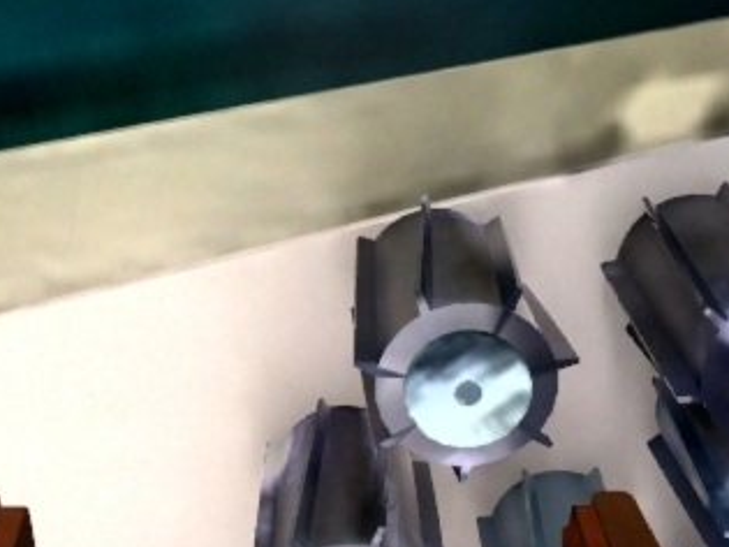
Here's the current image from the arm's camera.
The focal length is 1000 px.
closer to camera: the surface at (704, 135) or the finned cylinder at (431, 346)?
The finned cylinder at (431, 346).
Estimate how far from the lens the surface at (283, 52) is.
27.2 cm.
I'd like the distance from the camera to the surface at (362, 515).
24.6 cm.
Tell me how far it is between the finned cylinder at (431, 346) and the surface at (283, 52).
10.2 cm.
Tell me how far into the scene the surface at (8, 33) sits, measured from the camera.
26.7 cm.
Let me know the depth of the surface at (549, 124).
27.6 cm.
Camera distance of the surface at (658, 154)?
27.4 cm.
